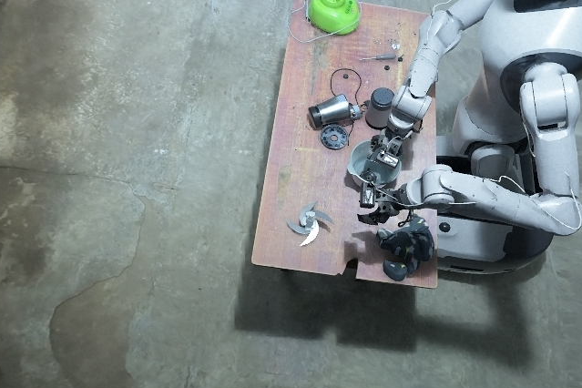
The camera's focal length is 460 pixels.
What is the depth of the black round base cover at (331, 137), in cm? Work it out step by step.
Real size ≈ 10.5 cm
Opposite edges: (320, 137), (348, 137)
Size in pixels = 348 - 320 = 28 px
Depth = focal length * real size / size in pixels = 460 * 10.5 / 28 = 172.5 cm
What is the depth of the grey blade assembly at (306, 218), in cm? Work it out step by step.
Real size ≈ 9.2 cm
Opposite edges: (301, 211), (317, 233)
Size in pixels = sqrt((317 - 301)^2 + (233 - 211)^2) = 27 px
Depth = focal length * real size / size in pixels = 460 * 9.2 / 27 = 156.7 cm
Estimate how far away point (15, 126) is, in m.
2.428
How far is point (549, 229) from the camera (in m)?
1.161
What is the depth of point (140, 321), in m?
2.076
